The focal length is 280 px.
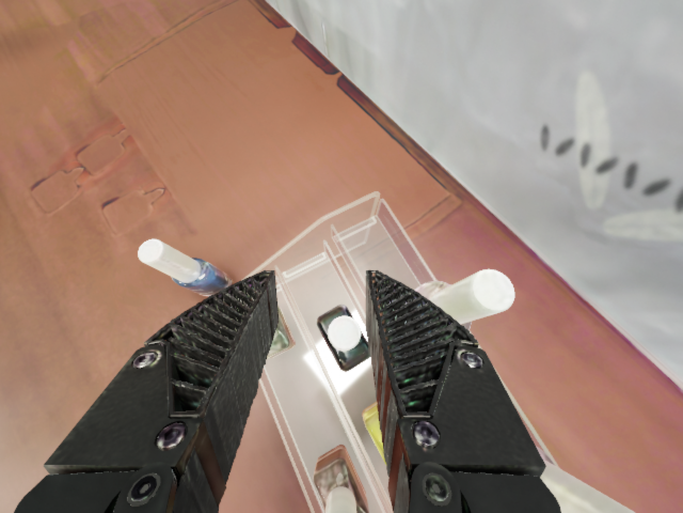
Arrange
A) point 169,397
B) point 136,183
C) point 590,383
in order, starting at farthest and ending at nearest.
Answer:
point 136,183 → point 590,383 → point 169,397

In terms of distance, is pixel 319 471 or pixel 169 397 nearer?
pixel 169 397

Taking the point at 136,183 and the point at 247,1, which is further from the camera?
the point at 247,1

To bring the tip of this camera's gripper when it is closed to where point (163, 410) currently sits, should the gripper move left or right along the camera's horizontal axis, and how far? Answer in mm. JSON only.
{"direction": "left", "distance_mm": 28}

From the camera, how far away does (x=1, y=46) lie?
33.5 centimetres

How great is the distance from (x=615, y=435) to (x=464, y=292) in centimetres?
22.6

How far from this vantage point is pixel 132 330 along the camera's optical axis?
230mm

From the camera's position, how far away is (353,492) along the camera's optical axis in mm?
157

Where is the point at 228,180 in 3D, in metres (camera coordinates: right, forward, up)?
(-0.111, 0.276, 0.075)

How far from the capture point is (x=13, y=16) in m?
0.352

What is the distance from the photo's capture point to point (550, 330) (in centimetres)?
23.1

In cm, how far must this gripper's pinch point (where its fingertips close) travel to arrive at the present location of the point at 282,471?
16.2

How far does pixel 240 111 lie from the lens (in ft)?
0.997

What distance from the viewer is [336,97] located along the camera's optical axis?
0.311 meters

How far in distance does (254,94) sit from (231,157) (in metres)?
0.085

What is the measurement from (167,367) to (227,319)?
0.79 inches

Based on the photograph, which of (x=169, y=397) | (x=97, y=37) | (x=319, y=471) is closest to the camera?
(x=169, y=397)

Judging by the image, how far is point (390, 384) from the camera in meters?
0.065

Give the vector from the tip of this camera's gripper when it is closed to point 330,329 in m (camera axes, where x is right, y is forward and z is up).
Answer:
(0.003, 0.013, -0.018)

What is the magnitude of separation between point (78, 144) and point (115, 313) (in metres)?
0.191

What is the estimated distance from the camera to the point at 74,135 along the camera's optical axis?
0.962 feet

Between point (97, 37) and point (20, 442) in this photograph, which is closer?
point (20, 442)

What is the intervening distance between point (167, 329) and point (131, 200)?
25.2cm

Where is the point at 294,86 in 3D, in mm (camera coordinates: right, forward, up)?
(-54, 316, 192)

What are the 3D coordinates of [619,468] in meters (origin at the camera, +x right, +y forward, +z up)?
(0.199, 0.201, -0.152)

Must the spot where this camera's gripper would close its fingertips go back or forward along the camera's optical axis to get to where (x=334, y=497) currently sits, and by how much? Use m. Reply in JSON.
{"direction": "forward", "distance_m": 0.027}

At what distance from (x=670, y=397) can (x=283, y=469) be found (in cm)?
29.8
